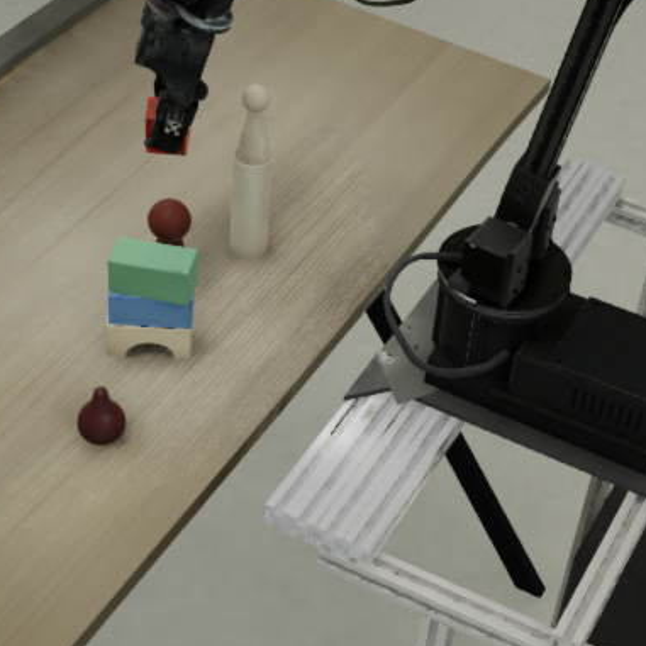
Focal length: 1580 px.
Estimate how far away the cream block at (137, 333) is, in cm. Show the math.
True size ≈ 5.9 cm
Opposite edges: (107, 333), (191, 335)
Size in the image = √((191 − 107)² + (335 − 333)²) = 84 px
Depth = focal length × true size ÷ size in the image = 1580 × 5.9 ÷ 84 = 111.0 cm
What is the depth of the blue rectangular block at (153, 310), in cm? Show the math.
True size ≈ 5.9 cm
Opposite edges: (108, 310), (193, 310)
Size in the image = 193 − 108 = 85 px
Depth = focal length × true size ÷ size in the image = 1580 × 5.9 ÷ 85 = 109.7 cm
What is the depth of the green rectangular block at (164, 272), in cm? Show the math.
True size ≈ 6.4 cm
Opposite edges: (107, 263), (198, 278)
Size in the image = √((198 − 107)² + (278 − 263)²) = 92 px
Depth = focal length × true size ÷ size in the image = 1580 × 6.4 ÷ 92 = 109.9 cm
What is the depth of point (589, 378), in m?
1.10
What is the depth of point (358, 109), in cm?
142.0
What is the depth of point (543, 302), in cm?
109.9
